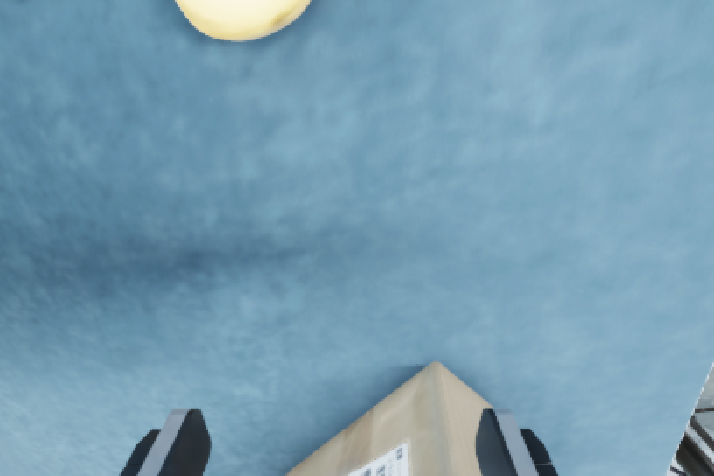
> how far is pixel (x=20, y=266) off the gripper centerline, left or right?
Left: 24.6 cm
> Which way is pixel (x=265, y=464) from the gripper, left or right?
Left
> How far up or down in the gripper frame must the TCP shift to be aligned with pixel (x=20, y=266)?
Down: 3.8 cm
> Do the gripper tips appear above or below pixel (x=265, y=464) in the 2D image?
Above
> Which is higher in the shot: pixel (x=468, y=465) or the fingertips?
The fingertips
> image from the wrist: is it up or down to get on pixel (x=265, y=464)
Down
